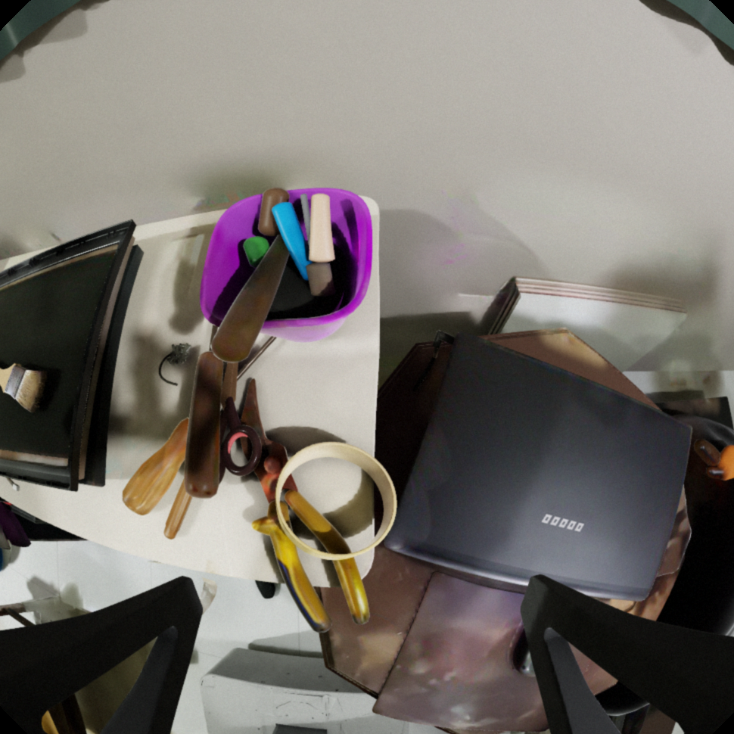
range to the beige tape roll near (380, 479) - 9.7 inches
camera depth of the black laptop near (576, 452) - 11.6 inches
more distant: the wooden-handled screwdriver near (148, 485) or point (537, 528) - Point (537, 528)
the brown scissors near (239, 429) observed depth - 10.0 inches
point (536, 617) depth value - 2.5 inches
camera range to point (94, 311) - 10.3 inches
